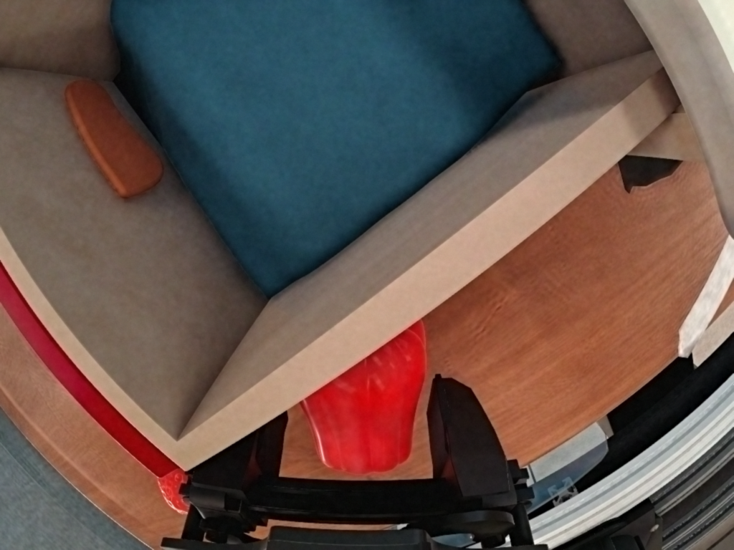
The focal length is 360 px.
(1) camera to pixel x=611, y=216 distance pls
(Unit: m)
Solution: roughly 0.119m
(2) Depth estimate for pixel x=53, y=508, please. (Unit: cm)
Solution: roughly 19.0cm
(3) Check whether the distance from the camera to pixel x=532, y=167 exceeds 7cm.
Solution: no
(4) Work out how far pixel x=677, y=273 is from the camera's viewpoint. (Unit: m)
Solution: roughly 0.125m
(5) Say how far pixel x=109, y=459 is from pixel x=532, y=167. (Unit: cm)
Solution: roughly 27.2cm
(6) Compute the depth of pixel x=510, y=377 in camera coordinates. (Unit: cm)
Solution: roughly 14.2cm
